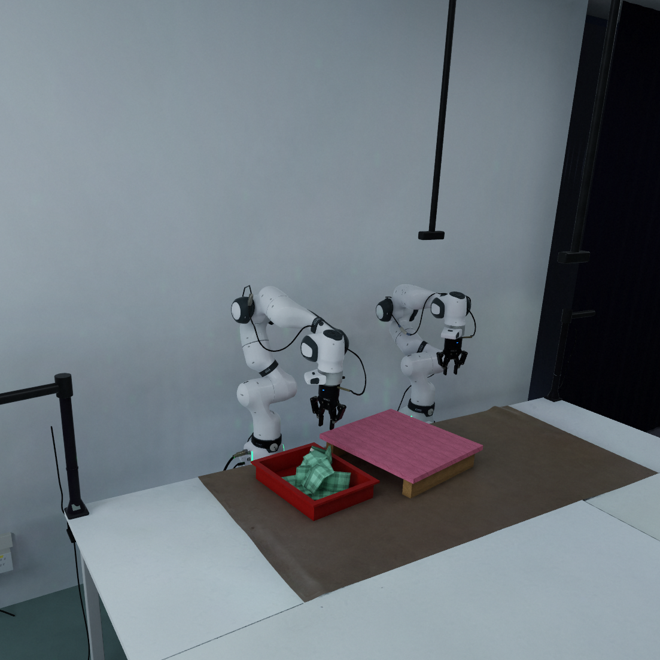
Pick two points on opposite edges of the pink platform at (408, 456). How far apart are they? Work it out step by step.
Real size ~ 51.1 cm
Opposite edges: (336, 427), (455, 475)
Size in pixels = sqrt((455 - 336)**2 + (475 - 427)**2) = 128 px
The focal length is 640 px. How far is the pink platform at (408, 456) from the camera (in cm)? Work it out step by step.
Depth = focal length * real size / size in pixels = 640 * 51.1 / 128 = 255.5 cm
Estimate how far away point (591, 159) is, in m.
1.599
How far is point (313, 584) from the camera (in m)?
1.781
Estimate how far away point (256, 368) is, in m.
2.541
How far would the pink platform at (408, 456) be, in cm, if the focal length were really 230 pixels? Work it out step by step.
Depth = focal length * real size / size in pixels = 230 * 51.1 / 128 = 91.8 cm
